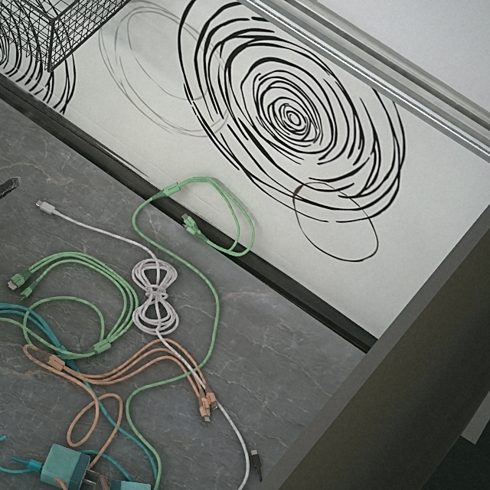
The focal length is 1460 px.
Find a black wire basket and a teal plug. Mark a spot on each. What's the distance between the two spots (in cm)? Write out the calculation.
Black wire basket: at (93, 31), depth ≈ 163.9 cm
Teal plug: at (65, 462), depth ≈ 163.2 cm
Difference across the image ≈ 48.2 cm
Depth difference = 163.9 − 163.2 = 0.7 cm
Total distance = √(difference across the image² + depth difference²) = √(48.2² + 0.7²) = 48.2 cm
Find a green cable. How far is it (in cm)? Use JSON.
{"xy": [190, 224], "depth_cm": 187.4}
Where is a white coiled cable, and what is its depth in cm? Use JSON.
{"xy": [155, 294], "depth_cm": 179.3}
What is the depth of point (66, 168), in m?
1.91
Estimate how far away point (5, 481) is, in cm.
163.7
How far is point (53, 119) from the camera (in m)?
1.99
